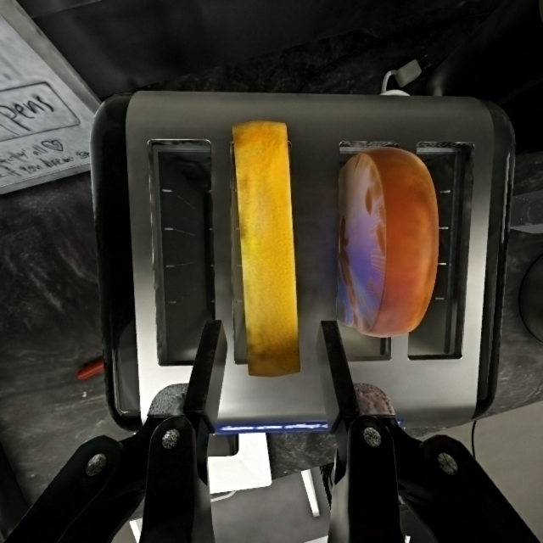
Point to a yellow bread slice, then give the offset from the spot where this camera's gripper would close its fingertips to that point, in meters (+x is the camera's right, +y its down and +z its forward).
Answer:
(267, 354), offset (-0.002, 0.007, -0.012)

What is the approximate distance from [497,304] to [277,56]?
1.217 feet

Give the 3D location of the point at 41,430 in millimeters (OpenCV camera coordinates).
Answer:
(-333, 231, 342)

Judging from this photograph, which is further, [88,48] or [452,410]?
[88,48]

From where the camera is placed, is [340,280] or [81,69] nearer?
[340,280]

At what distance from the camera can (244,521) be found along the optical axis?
484mm

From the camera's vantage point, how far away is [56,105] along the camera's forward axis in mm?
227

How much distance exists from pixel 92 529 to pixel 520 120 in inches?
20.09

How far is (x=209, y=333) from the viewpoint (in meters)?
0.096

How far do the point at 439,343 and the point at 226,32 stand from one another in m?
0.382

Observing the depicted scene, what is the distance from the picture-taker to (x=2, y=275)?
0.321 metres

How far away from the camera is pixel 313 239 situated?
0.478ft

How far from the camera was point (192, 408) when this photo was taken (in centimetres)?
7.5

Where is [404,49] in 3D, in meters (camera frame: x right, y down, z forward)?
(0.178, -0.298, 0.316)

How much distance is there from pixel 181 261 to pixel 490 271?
0.228 metres

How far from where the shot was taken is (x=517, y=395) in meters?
0.366

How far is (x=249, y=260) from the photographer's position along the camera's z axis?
0.098 m

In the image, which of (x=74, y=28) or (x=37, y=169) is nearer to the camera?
(x=74, y=28)
